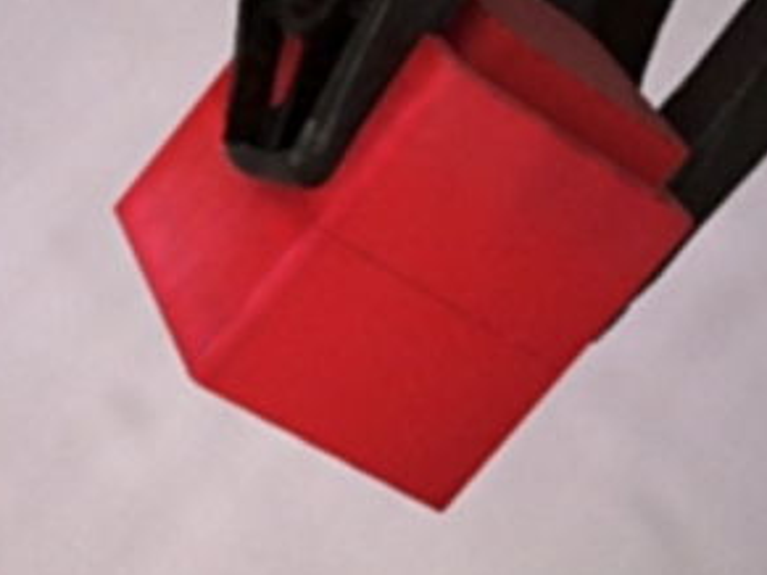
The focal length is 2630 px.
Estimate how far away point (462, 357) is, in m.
0.237
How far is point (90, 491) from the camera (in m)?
0.409
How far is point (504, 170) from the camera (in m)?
0.227
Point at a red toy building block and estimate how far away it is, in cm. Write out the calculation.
Position in the image: (544, 156)
Edges: (234, 403), (570, 18)
Apparent size = √((570 − 234)² + (403 − 18)²) = 511 px
Real size ≈ 4.8 cm
Depth = focal length × real size ÷ apparent size = 2630 × 4.8 ÷ 511 = 24.7 cm
